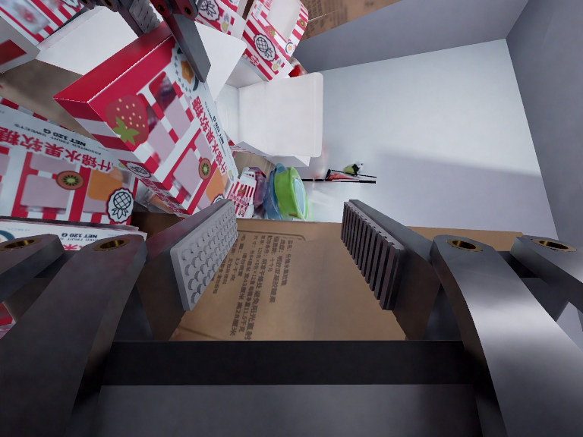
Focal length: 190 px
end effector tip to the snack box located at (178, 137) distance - 15.8 centimetres.
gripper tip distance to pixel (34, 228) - 37.4 centimetres.
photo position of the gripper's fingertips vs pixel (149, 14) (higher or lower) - Lower.
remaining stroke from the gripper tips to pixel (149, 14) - 10.4 centimetres.
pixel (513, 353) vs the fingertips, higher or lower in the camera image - Lower.
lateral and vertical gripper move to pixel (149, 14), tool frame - Left 11.7 centimetres, up 14.4 centimetres.
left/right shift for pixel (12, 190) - Left 34.1 centimetres.
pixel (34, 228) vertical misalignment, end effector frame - Down 6.2 centimetres.
